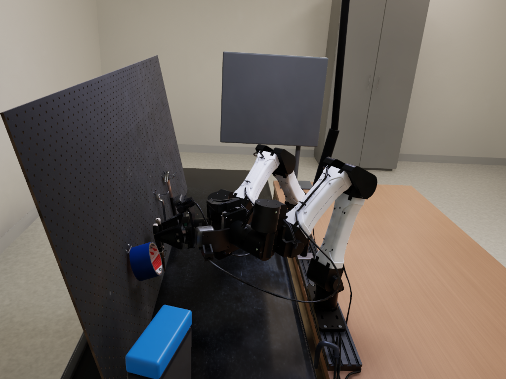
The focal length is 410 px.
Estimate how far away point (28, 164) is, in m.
0.59
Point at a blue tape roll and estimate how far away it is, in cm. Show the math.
Position in the image: (146, 260)
Edges: (140, 244), (150, 278)
Span in pixels = √((150 - 140)² + (278 - 244)²) = 35 px
Physical span ≈ 8.2 cm
Depth = focal length · physical span / span in pixels = 410 · 8.2 / 35 = 96.1 cm
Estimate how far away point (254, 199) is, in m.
1.18
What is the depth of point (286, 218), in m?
0.95
